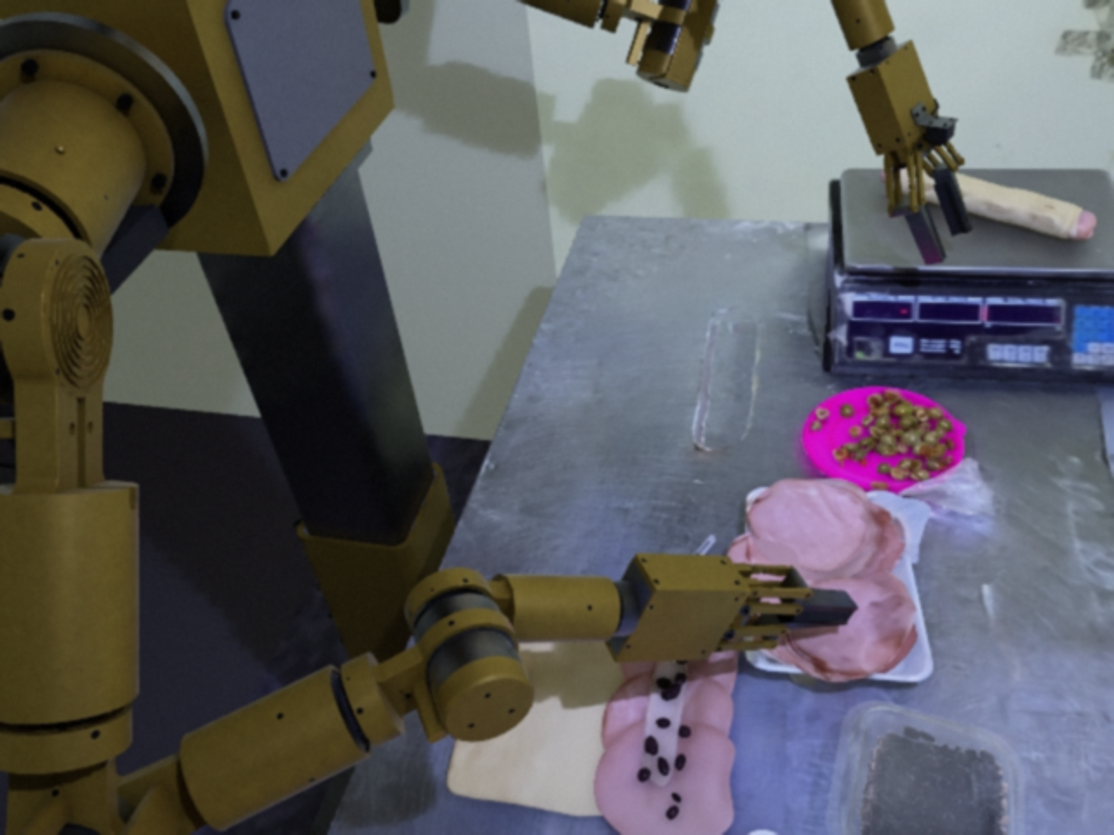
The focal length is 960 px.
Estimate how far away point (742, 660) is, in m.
0.92
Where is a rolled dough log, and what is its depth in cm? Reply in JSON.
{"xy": [1010, 206], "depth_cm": 119.6}
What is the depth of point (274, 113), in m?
0.83
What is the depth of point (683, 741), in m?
0.85
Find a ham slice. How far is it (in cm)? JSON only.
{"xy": [813, 531], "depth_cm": 99.2}
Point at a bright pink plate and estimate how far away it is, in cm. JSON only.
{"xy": [831, 432], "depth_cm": 114.0}
